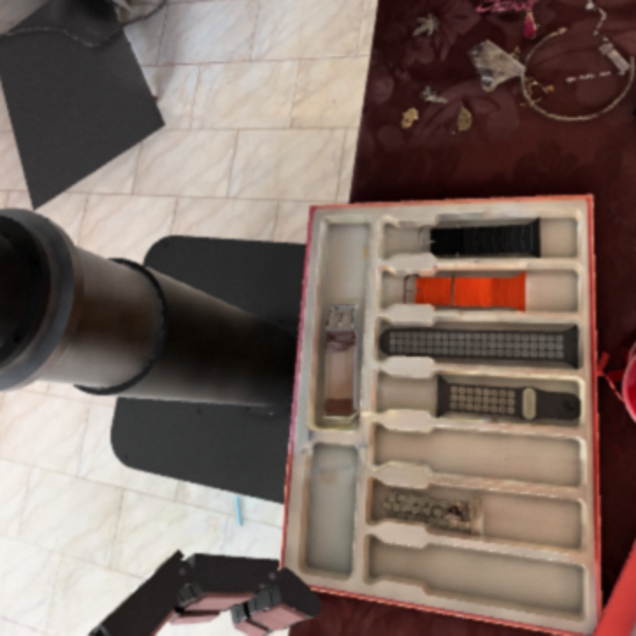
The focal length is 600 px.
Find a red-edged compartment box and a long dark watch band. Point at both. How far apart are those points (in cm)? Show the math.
Red-edged compartment box: at (524, 478), depth: about 46.0 cm
Long dark watch band: at (494, 350), depth: about 48.2 cm
Difference across the image: about 9.8 cm
Depth difference = 48.2 - 46.0 = 2.2 cm
Distance = sqrt(difference across the image^2 + depth difference^2) = sqrt(9.8^2 + 2.2^2) = 10.0 cm
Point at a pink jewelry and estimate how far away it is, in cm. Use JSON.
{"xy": [527, 25], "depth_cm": 51.6}
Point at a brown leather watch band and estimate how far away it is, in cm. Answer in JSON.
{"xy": [334, 357], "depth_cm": 52.2}
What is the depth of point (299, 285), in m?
1.258
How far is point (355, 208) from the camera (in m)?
0.532
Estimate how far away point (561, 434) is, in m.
0.441
